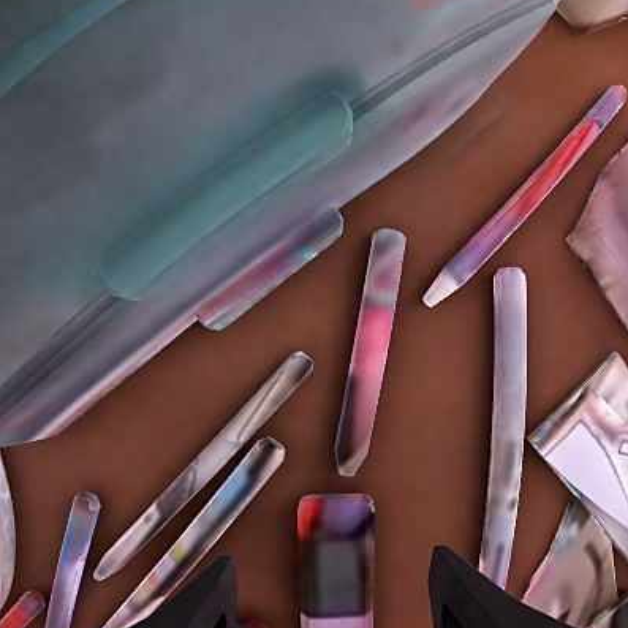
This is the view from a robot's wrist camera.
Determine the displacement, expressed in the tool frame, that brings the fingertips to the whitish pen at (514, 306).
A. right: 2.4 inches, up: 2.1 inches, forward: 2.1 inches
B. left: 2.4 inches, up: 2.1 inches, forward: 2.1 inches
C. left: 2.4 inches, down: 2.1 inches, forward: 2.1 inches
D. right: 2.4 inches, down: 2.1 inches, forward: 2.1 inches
A.
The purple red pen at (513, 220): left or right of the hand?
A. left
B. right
B.
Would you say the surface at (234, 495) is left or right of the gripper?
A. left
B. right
A.
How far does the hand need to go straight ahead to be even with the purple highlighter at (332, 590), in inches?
0.9 inches.
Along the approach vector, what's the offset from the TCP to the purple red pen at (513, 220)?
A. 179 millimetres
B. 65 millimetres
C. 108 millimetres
B.
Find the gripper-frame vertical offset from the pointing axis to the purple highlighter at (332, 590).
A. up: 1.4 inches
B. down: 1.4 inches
B.
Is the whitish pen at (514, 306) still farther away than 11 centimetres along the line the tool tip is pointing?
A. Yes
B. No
B.
